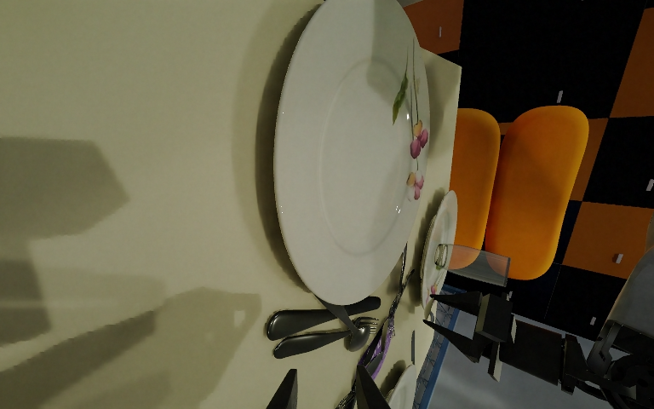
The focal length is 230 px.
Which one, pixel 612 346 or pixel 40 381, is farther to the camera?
pixel 612 346

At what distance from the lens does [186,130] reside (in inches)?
4.25

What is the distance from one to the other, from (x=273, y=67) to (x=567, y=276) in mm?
1674

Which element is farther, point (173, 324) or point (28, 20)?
point (173, 324)

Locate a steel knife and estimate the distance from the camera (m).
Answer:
[292,320], 0.182 m

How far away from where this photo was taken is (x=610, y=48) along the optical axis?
867 mm

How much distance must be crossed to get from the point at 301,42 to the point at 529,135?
93.2 centimetres

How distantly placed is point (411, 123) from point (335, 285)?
0.21 meters

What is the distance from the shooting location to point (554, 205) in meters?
0.80

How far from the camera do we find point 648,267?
0.837ft

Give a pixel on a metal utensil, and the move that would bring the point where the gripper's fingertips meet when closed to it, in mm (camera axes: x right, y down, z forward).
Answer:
[289,345], offset (-31, 39, 87)

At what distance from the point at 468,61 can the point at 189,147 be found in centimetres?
144.2

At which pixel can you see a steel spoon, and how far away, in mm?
(361, 341), 266 mm

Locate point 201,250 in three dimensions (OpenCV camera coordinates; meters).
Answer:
(-0.066, 0.024, 0.122)

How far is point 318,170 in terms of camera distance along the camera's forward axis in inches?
6.32

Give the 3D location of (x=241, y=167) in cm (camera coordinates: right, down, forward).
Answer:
(-4.9, -2.1, 13.3)

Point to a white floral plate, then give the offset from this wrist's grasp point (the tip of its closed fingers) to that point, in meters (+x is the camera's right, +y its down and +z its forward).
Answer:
(358, 194), offset (0.031, -0.085, 0.122)

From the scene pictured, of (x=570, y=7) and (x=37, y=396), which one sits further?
(x=570, y=7)

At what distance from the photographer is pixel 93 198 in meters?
0.09

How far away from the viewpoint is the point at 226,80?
0.12 m

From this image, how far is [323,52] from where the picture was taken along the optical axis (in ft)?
0.45
